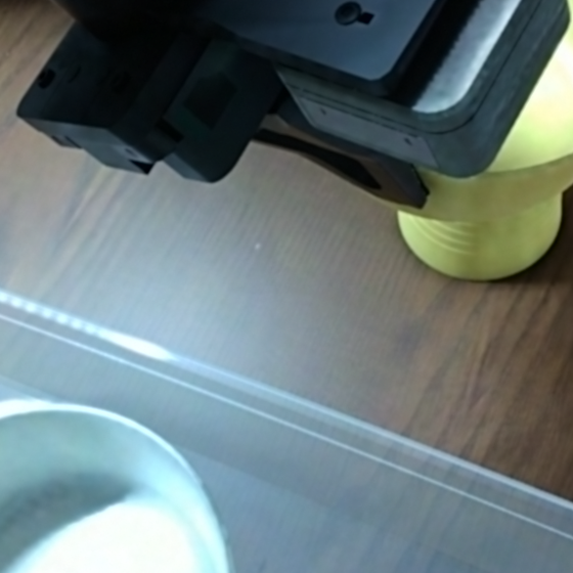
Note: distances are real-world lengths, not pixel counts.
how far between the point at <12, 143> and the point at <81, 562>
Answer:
27.5 cm
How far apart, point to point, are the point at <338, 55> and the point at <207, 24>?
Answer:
3.1 cm
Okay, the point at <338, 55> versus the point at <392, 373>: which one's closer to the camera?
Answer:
The point at <338, 55>
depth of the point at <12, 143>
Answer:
51.4 cm
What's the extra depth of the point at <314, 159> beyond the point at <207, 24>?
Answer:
9.9 cm
